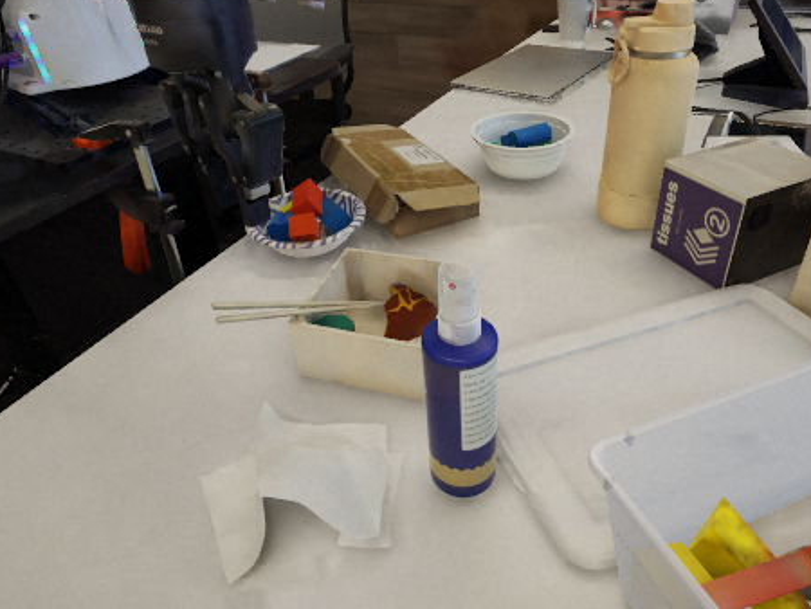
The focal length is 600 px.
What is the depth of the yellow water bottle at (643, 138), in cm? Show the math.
Physical span ≈ 20.8 cm
Opposite edges: (626, 228), (660, 52)
Apparent span = √((660 - 626)² + (228 - 52)²) = 179 px
Distance = focal length × physical span / apparent span = 600 × 20.8 / 179 = 69.7 cm
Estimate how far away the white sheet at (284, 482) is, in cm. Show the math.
Physical span ≈ 15.1 cm
Opposite edges: (207, 500), (401, 457)
Apparent span = √((401 - 207)² + (500 - 457)²) = 199 px
Distance = focal length × physical span / apparent span = 600 × 15.1 / 199 = 45.5 cm
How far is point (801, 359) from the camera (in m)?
0.534
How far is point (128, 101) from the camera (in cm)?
80.6
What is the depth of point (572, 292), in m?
0.651
